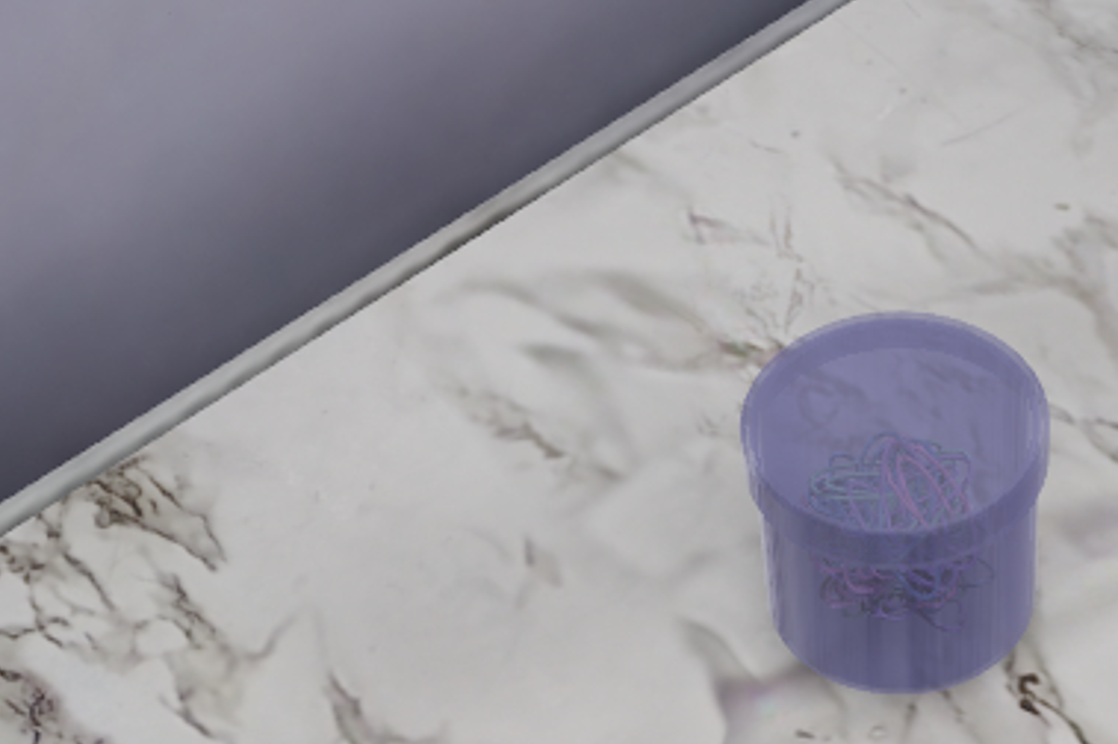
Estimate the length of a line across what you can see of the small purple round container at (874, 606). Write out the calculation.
Real size ≈ 5.1 cm
Edge pixels: (767, 605), (1035, 594)
Size in pixels = √((1035 − 767)² + (605 − 594)²) = 268 px
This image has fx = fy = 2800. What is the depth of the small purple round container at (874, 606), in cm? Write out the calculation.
Distance = focal length × real size / size in pixels = 2800 × 5.1 / 268 = 53.3 cm
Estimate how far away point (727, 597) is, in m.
0.560
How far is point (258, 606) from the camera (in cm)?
57.4
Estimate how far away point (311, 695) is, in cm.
55.7
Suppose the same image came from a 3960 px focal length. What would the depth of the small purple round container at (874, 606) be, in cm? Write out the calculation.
Distance = focal length × real size / size in pixels = 3960 × 5.1 / 268 = 75.4 cm
